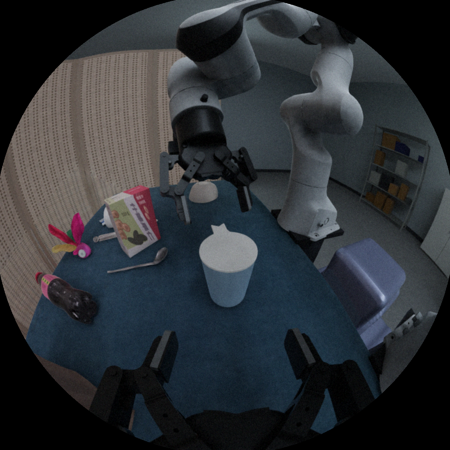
Measured from the fingertips, the pale blue cup at (226,293) is 11.5 cm away.
Straight-line range from the fingertips to the surface at (130,193): 33.5 cm.
The forward distance from the fingertips along the gripper's axis to the cola bottle at (59,288) is 5.8 cm.
From the look of it, the silver spoon is 31.8 cm from the camera.
The off-center distance of the cola bottle at (59,288) from the gripper centerline is 32.6 cm left.
The Euclidean distance from the gripper fingertips to the surface at (141,238) is 33.3 cm.
Seen from the wrist camera, the silver spoon is offset from the fingertips by 14.9 cm left.
For the fingertips to be even with the surface at (240,160), the arm must advance 16.5 cm.
